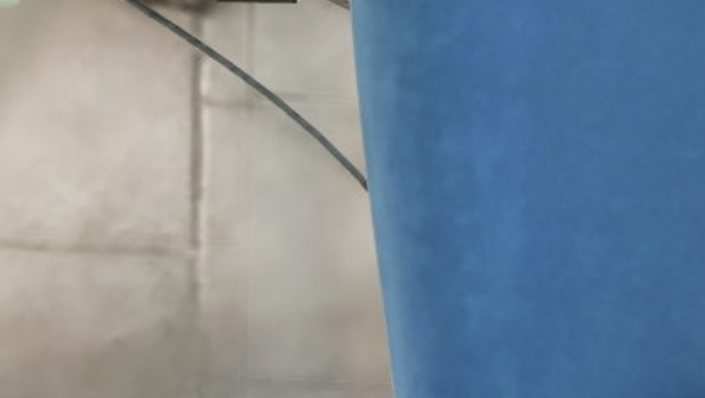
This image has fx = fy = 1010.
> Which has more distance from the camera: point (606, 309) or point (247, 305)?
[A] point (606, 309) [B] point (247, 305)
[B]
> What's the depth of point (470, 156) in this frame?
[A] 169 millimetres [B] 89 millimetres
[A]
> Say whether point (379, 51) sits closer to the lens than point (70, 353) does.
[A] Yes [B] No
[A]
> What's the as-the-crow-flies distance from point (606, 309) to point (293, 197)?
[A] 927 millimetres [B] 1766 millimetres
[A]
